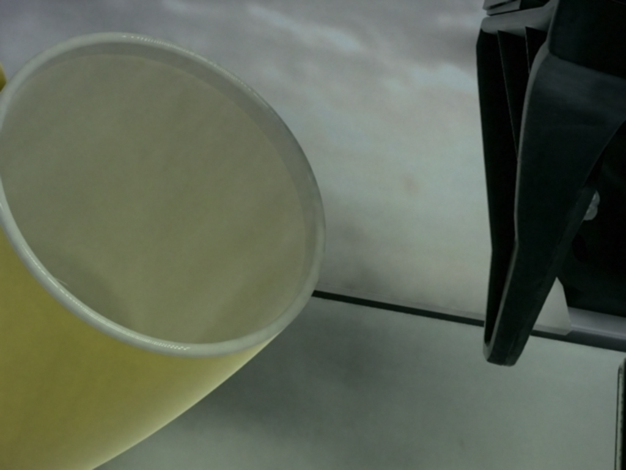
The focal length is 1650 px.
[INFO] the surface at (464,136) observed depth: 56.2 cm
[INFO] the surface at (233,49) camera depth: 52.8 cm
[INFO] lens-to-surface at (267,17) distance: 54.3 cm
